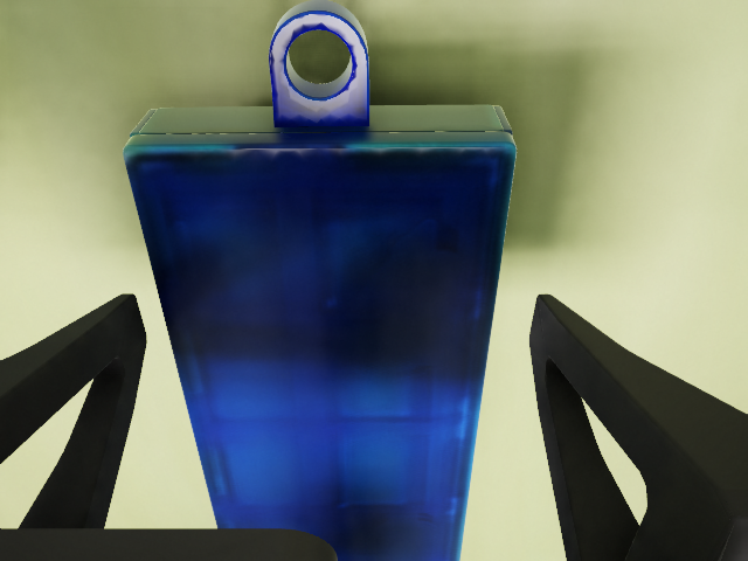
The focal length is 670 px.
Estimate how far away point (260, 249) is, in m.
0.138
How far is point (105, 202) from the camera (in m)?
0.181
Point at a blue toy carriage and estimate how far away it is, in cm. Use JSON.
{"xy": [293, 414], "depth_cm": 16.8}
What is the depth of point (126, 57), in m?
0.157
